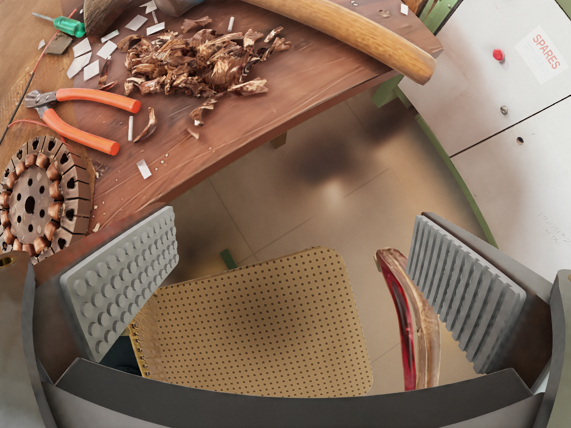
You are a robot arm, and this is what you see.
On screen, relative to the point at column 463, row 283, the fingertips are higher.
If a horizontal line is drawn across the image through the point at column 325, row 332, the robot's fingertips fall above it.
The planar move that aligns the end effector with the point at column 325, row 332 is 6 centimetres to the right and 30 centimetres down.
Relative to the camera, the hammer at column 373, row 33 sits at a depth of 19 centimetres.
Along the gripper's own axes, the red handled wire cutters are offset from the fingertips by 14 centimetres to the left, 7 centimetres up and 11 centimetres forward.
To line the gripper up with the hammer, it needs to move 7 centimetres to the right.
